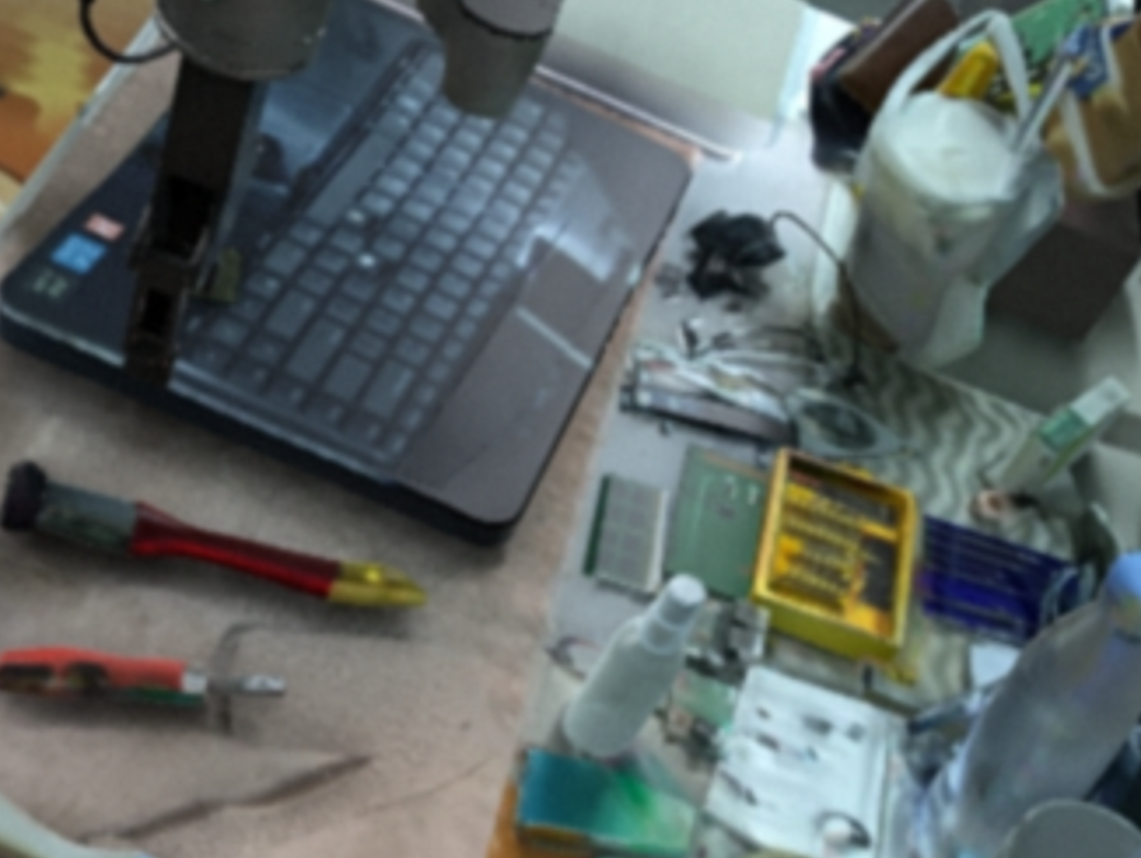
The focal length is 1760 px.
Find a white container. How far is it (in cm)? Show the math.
Location: (911, 299)
Edges: (867, 140), (1036, 238)
Span in the image = sqrt((1036 - 867)**2 + (238 - 140)**2) = 195 px
True span ~ 10.7 cm
Depth = focal length * true span / span in the image = 1760 * 10.7 / 195 = 96.6 cm
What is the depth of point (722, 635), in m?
0.838
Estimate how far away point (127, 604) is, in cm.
72.4
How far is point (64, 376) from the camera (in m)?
0.787
